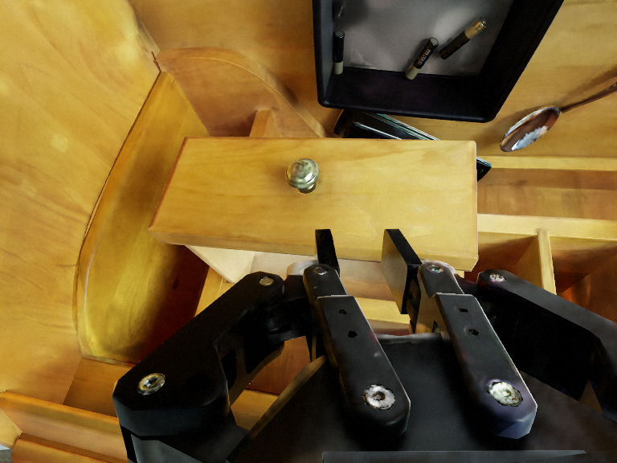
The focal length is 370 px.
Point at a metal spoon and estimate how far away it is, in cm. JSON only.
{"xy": [540, 116], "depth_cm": 39.6}
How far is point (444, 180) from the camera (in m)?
0.221
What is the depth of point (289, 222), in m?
0.229
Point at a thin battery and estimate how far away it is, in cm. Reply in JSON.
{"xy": [337, 64], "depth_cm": 36.6}
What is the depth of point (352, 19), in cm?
33.1
